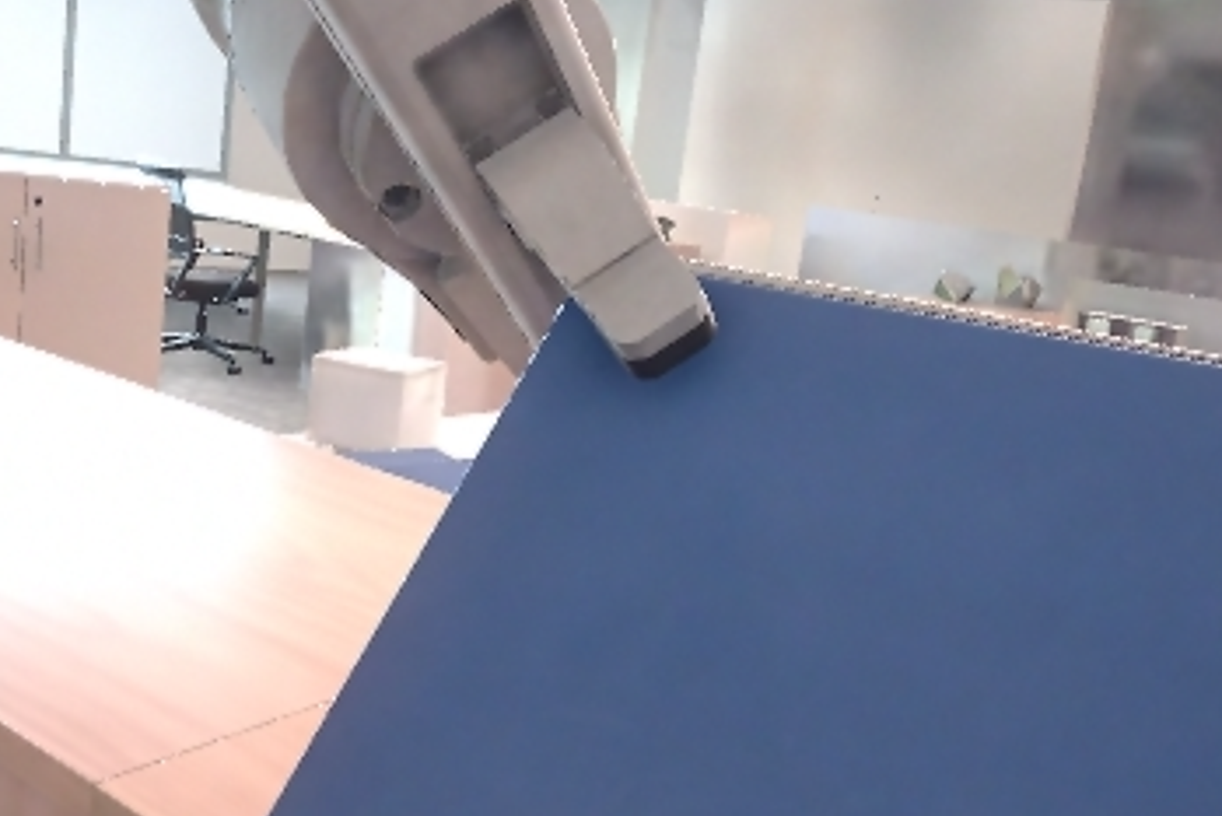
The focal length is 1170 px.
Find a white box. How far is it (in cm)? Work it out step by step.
Position in the image: (386, 397)
Endpoints: (308, 394), (440, 406)
Apparent span = sqrt((440 - 308)^2 + (406 - 394)^2) = 133 px
Real span: about 17.4 cm
Depth = focal length * real span / apparent span = 1170 * 17.4 / 133 = 153.1 cm
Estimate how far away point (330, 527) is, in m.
0.785
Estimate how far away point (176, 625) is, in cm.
59.7
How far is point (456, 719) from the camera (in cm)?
17.6
